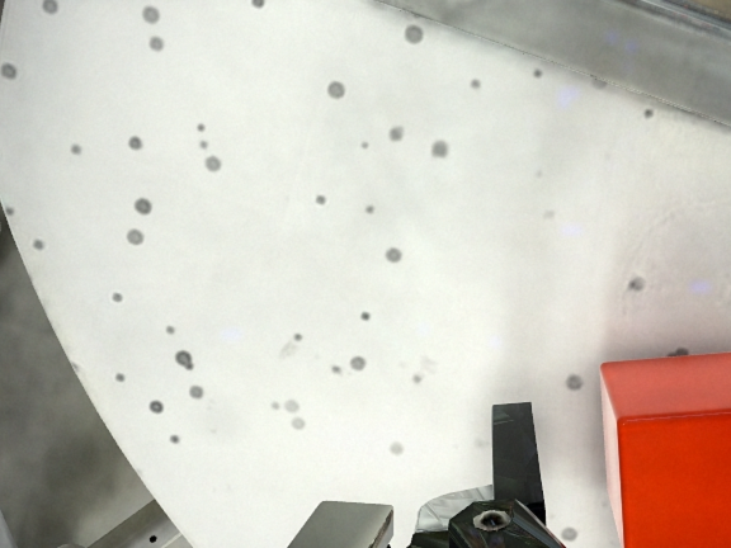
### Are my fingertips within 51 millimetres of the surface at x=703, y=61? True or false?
False.

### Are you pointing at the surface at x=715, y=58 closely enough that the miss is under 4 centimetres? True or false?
False.

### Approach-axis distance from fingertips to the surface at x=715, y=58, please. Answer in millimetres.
13 millimetres.

